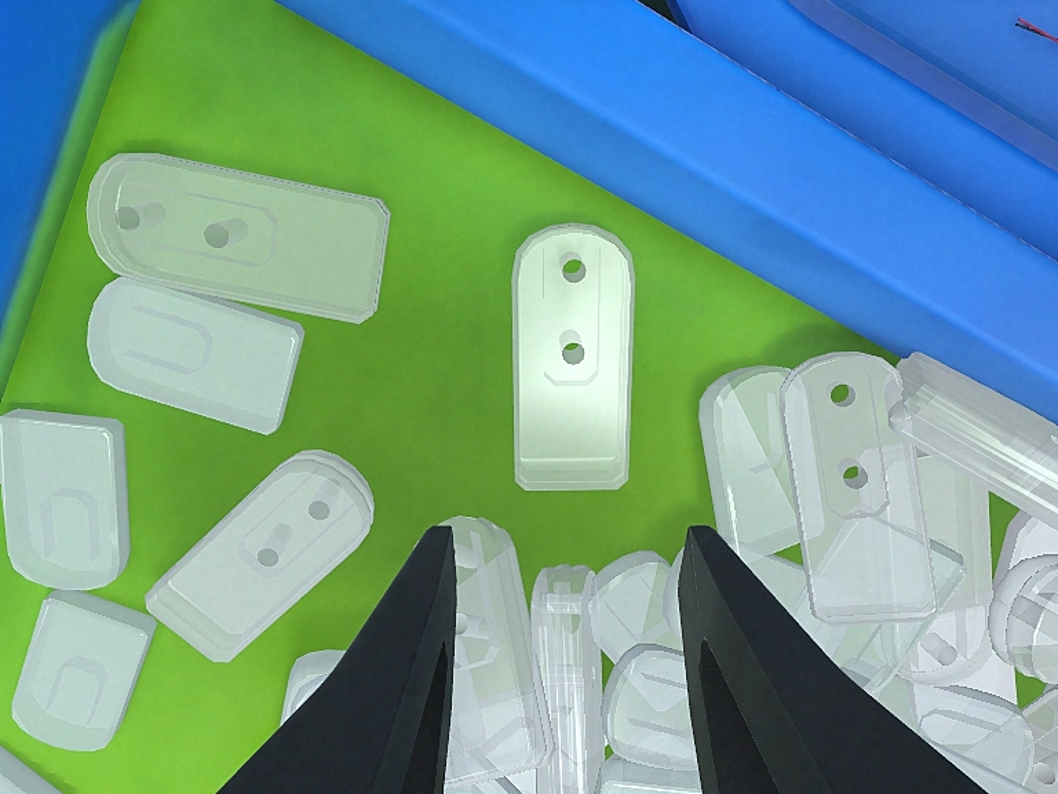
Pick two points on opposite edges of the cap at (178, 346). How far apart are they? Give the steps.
True size ≈ 3.6 cm
Opposite edges: (89, 319), (291, 381)
Apparent size = √((291 - 89)² + (381 - 319)²) = 211 px
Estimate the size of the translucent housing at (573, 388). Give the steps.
True size ≈ 4.8 cm
Opposite edges: (573, 223), (573, 490)
Apparent size = 490 - 223 = 267 px
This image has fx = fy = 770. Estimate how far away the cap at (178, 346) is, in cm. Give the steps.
Distance = focal length × true size / apparent size = 770 × 3.6 / 211 = 13.1 cm
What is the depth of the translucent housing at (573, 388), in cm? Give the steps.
Distance = focal length × true size / apparent size = 770 × 4.8 / 267 = 13.8 cm
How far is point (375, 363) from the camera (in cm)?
14.6
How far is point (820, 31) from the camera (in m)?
0.12
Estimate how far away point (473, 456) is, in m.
0.15
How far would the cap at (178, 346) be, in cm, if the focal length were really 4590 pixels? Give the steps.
Distance = focal length × true size / apparent size = 4590 × 3.6 / 211 = 78.3 cm
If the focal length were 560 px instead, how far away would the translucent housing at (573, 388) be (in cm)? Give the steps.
Distance = focal length × true size / apparent size = 560 × 4.8 / 267 = 10.1 cm
